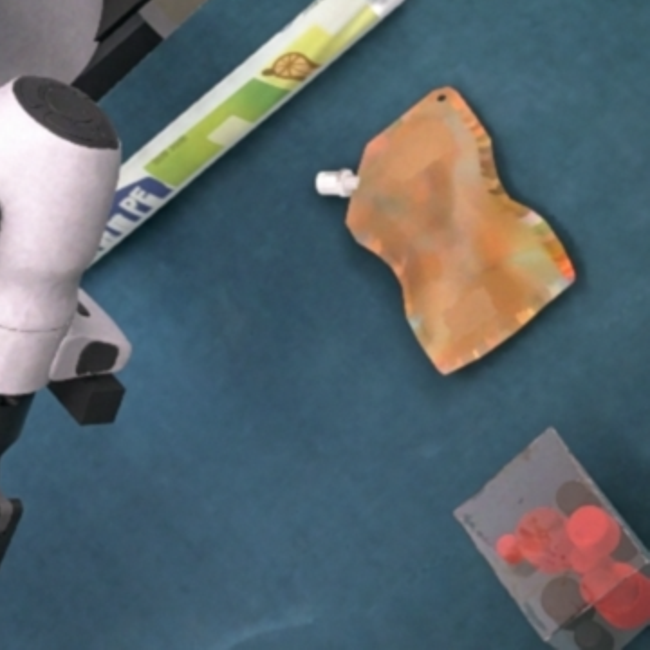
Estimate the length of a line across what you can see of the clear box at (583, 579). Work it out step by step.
Actual span: about 13.0 cm
Edge pixels: (499, 471), (630, 640)
Apparent span = sqrt((630 - 499)^2 + (640 - 471)^2) = 214 px
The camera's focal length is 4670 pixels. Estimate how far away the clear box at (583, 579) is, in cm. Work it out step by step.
Distance = focal length * actual span / apparent span = 4670 * 13.0 / 214 = 283.7 cm
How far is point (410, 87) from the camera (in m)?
3.03
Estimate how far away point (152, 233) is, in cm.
307.5
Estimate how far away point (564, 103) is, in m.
2.98
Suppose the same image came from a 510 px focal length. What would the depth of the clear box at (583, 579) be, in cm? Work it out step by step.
Distance = focal length * actual span / apparent span = 510 * 13.0 / 214 = 31.0 cm
